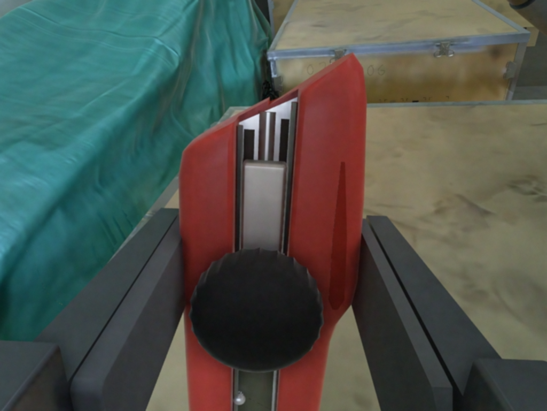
Question: How far away does the red utility knife located at (294, 158) sit from the point where this was shot?
Answer: Around 0.059 m

Question: In this image, which is closer: pixel (17, 112) or pixel (473, 213)?
Answer: Pixel (473, 213)

Question: nearer the camera? pixel (146, 230) or pixel (181, 395)
Answer: Pixel (146, 230)

Question: Check: pixel (541, 172) nearer than 0.8 m to camera? (yes/no)
Answer: Yes

